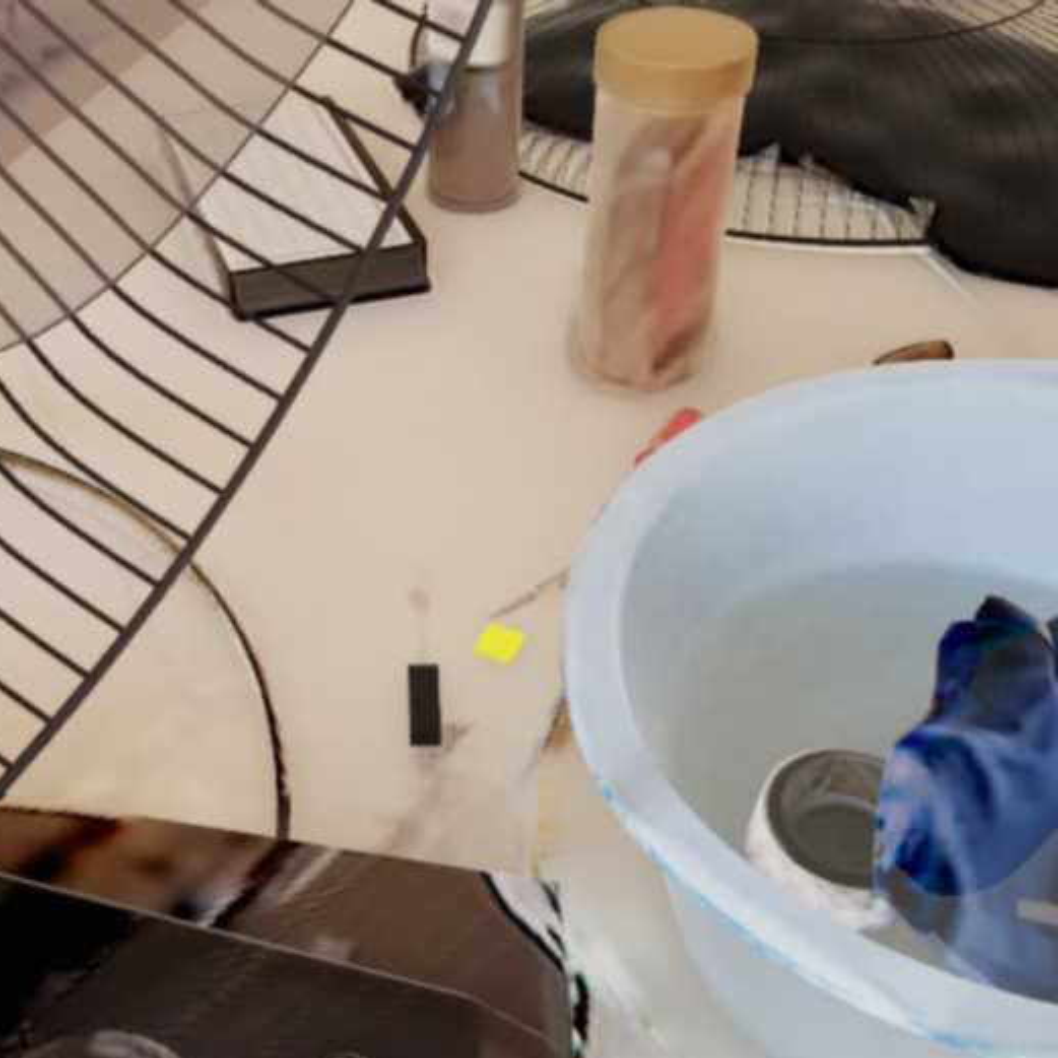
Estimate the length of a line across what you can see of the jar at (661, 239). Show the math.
Real size ≈ 6.1 cm
Endpoints: (585, 234), (722, 244)
Size in the image = √((722 − 585)² + (244 − 234)²) = 137 px
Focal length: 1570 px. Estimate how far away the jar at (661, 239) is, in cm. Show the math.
Depth = focal length × real size ÷ size in the image = 1570 × 6.1 ÷ 137 = 69.9 cm
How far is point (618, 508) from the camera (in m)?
0.473
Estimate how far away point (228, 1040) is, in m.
0.386
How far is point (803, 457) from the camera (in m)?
0.520
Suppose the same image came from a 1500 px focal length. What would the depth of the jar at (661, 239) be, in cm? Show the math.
Depth = focal length × real size ÷ size in the image = 1500 × 6.1 ÷ 137 = 66.8 cm
